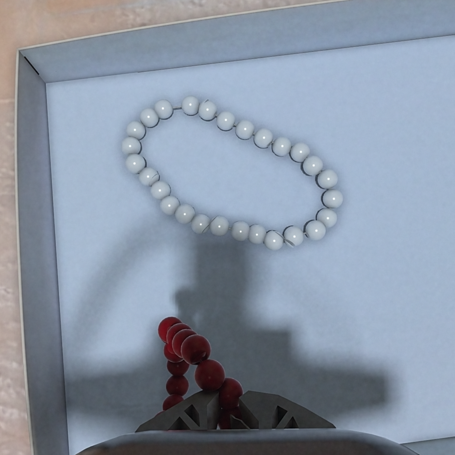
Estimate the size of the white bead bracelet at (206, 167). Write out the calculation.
Physical size: about 11.6 cm
Edge pixels: (125, 131), (333, 225)
Size in the image = sqrt((333 - 125)^2 + (225 - 131)^2) = 228 px
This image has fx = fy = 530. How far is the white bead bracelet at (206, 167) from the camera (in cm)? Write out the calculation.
Distance from the camera = focal length * physical size / size in the image = 530 * 11.6 / 228 = 27.0 cm
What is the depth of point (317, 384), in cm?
25.6
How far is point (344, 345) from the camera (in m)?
0.26
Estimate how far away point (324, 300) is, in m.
0.26
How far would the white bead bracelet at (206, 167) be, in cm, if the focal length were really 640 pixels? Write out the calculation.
Distance from the camera = focal length * physical size / size in the image = 640 * 11.6 / 228 = 32.6 cm
